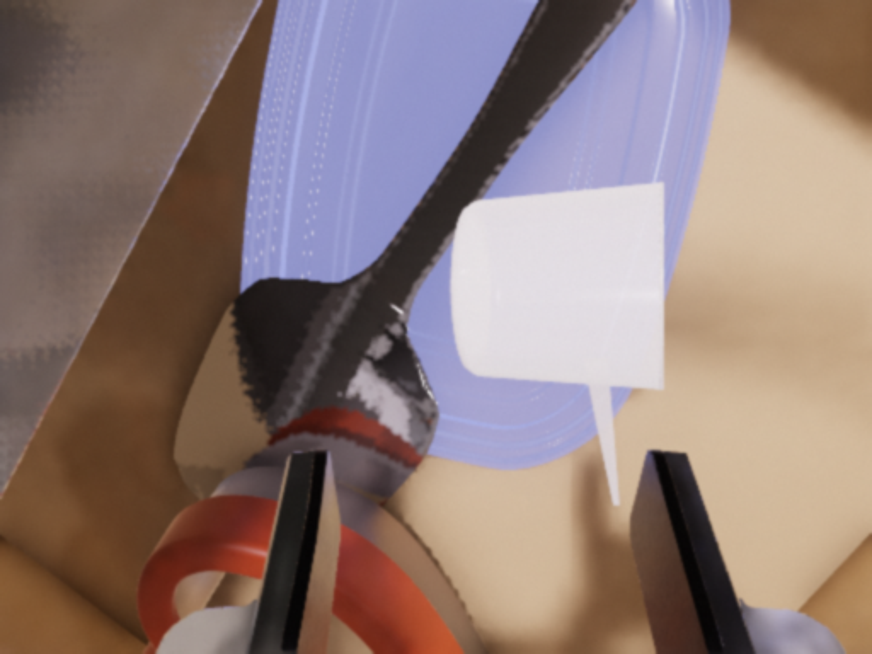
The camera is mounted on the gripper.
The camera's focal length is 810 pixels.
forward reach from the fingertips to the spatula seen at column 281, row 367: 0.080 meters
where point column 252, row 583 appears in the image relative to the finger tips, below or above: Below
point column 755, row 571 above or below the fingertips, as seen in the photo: Below
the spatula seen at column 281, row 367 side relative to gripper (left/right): Left
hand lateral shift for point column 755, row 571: 0.083 meters to the right
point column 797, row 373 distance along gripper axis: 0.072 meters
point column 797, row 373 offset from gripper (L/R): 0.090 meters to the right
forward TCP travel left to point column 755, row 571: 0.046 meters
